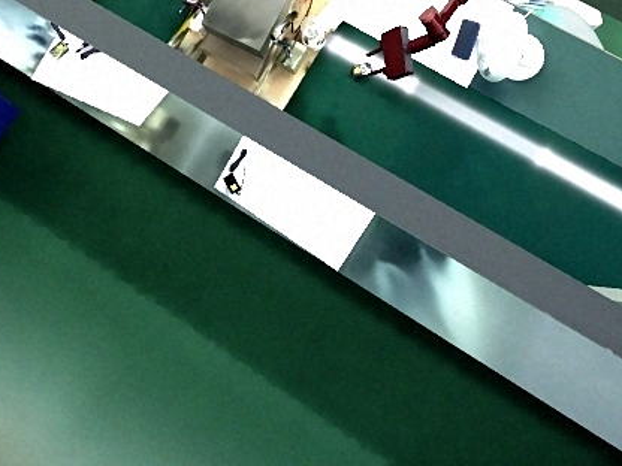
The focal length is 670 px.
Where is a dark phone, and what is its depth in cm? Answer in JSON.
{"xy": [470, 38], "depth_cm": 235.6}
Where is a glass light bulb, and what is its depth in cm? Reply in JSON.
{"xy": [316, 35], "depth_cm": 221.2}
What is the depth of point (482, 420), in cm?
298.3
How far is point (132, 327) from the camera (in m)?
3.244
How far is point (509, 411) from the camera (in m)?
2.971
